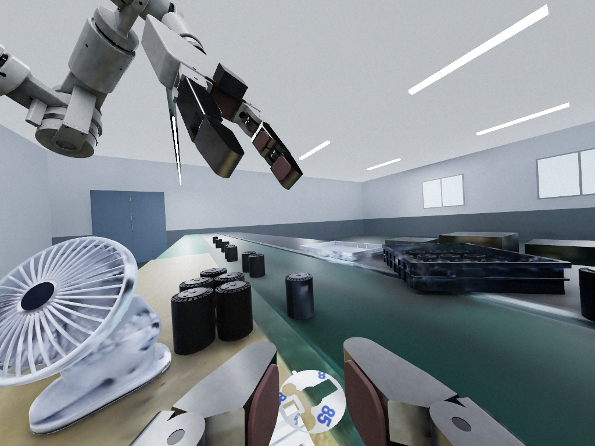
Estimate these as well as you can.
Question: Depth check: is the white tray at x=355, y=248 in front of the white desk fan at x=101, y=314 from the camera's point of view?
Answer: no

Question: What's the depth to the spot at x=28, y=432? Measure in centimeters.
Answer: approx. 18 cm

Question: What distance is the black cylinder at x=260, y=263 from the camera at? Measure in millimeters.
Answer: approx. 691 mm

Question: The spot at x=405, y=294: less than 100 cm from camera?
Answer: yes

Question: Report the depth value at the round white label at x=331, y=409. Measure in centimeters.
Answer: approx. 10 cm

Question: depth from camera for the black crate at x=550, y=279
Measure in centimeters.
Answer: approx. 40 cm

